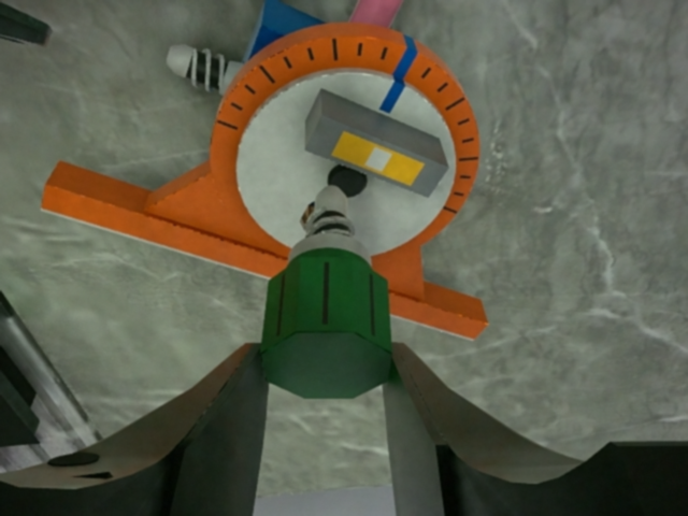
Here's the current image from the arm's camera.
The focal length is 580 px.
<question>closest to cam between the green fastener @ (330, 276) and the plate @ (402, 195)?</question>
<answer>The closer one is the green fastener.</answer>
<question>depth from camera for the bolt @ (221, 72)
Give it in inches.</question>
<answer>The depth is 8.3 in.</answer>
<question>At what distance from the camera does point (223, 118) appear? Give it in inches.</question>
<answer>It's roughly 7.6 in from the lens.</answer>
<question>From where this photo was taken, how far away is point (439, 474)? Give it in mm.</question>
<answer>81 mm or so.</answer>
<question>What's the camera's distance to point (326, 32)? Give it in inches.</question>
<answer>About 7.1 in from the camera.</answer>
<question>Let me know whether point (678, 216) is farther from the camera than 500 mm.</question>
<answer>No.</answer>
